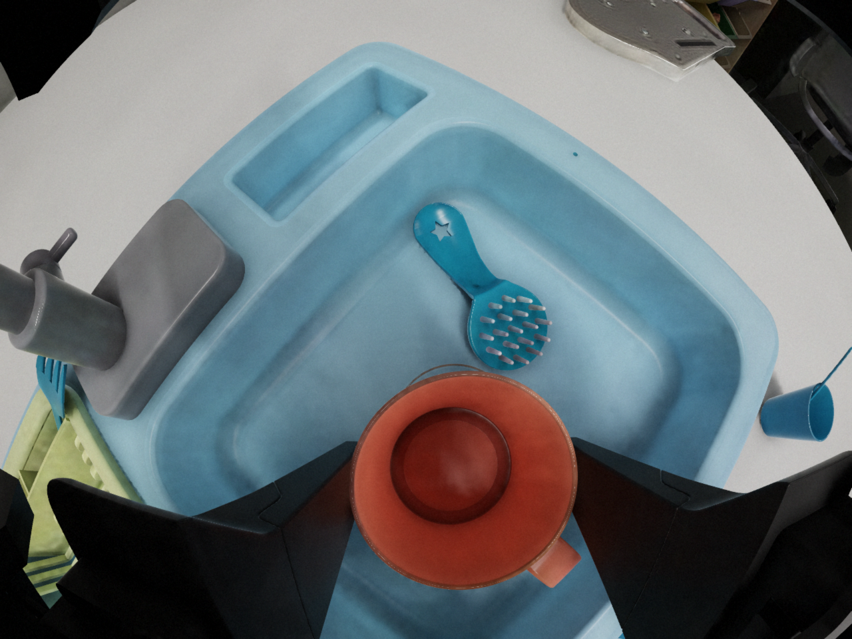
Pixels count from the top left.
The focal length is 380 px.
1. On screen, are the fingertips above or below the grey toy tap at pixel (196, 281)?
Below
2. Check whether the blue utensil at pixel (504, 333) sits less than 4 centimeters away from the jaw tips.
No
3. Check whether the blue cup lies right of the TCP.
Yes
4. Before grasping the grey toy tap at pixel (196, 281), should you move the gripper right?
No
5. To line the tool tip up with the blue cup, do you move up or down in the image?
Down
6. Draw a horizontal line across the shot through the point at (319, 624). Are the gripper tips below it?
No
